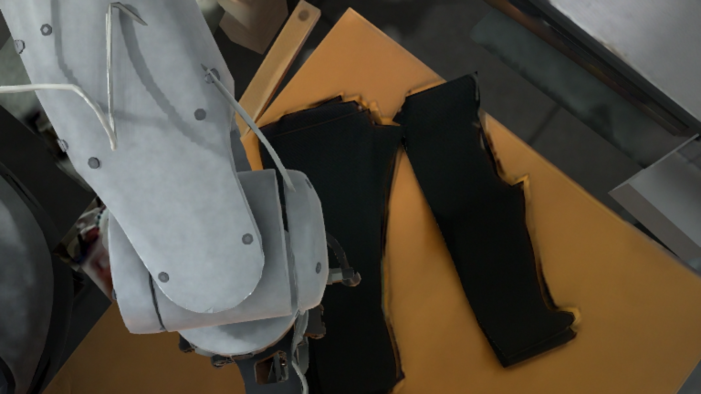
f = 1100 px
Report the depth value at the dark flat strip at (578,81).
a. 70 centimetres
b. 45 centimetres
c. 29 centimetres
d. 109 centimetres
d.

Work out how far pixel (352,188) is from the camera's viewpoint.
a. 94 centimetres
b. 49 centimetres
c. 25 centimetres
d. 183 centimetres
a.

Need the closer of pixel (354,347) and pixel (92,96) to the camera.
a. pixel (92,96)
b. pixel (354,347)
a.

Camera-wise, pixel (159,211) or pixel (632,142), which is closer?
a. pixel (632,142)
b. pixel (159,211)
b.

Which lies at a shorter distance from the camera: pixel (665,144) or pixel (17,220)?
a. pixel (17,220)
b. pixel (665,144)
b.

